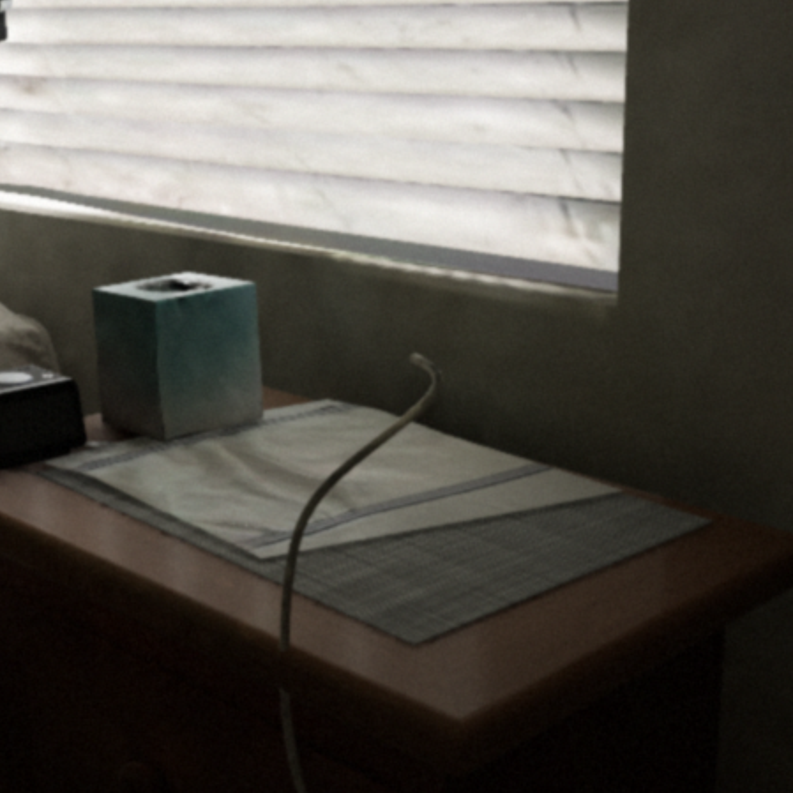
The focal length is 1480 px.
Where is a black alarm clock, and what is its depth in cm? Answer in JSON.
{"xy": [23, 405], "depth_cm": 128.4}
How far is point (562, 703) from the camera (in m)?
0.89
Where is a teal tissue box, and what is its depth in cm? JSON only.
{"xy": [181, 382], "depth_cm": 133.7}
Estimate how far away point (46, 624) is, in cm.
121.3
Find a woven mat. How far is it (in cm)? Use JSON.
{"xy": [460, 578], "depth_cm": 103.0}
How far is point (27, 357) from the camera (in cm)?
171.1
